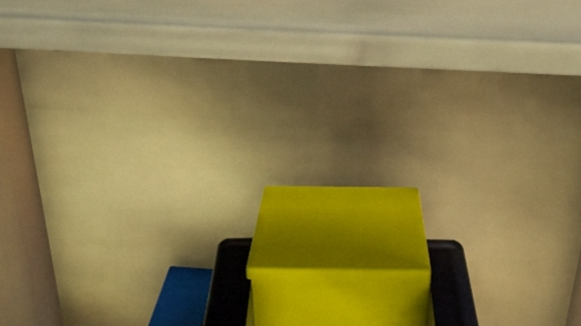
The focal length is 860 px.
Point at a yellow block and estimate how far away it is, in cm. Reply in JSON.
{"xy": [363, 260], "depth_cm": 13.9}
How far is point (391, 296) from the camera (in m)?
0.139
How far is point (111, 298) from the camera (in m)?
0.207
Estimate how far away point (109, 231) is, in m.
0.197
